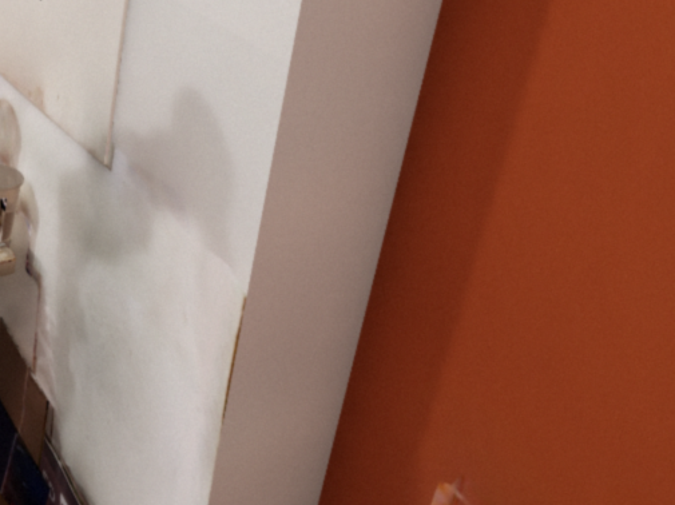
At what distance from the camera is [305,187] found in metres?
1.21

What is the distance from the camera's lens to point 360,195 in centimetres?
127.7

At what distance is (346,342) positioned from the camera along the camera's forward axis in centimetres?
140.1

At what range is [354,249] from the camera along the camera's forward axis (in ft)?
4.33

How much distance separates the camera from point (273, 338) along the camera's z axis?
1298mm

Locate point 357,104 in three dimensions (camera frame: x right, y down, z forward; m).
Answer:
(0.025, -0.191, 1.198)

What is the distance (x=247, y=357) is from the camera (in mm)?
1283

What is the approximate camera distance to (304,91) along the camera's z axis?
1.13 meters

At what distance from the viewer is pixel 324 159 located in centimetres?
120.5

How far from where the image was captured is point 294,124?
1.15 meters
